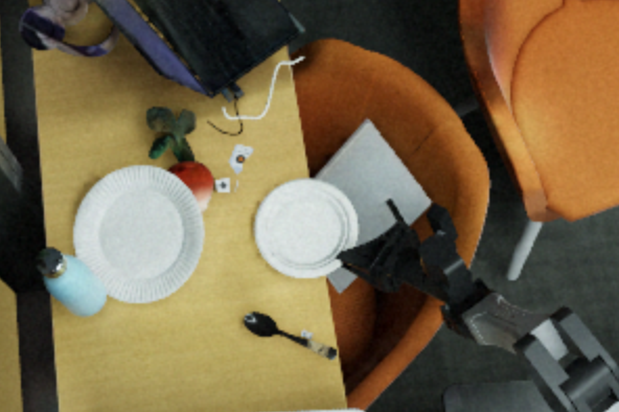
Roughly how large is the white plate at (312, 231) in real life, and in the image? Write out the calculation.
True span: about 17.1 cm
Edge pixels: (255, 227), (357, 227)
Span in the image = 357 - 255 = 102 px
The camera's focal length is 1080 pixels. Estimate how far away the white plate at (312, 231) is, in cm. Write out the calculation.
Depth = focal length * true span / span in the image = 1080 * 17.1 / 102 = 181.1 cm
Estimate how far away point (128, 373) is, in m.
1.747
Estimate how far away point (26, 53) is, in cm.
274.5
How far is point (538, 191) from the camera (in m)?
2.012
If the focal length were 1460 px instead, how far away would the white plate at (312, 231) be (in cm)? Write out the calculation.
Depth = focal length * true span / span in the image = 1460 * 17.1 / 102 = 244.8 cm
